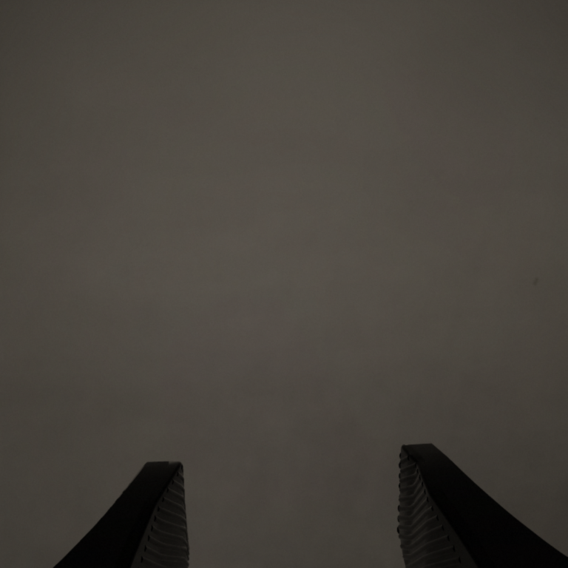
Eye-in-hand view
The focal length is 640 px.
Q1. Estimate how far from the lens the surface at [417, 69] is. (Unit: metres) Answer in JSON.
A1. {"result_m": 0.354}

Q2. How far does the camera sit from the surface at [175, 18] (metres)? Answer in JSON.
A2. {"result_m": 0.349}

Q3. From where this photo was taken, how far away is the surface at [174, 251] (metres)? Answer in JSON.
A3. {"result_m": 0.310}

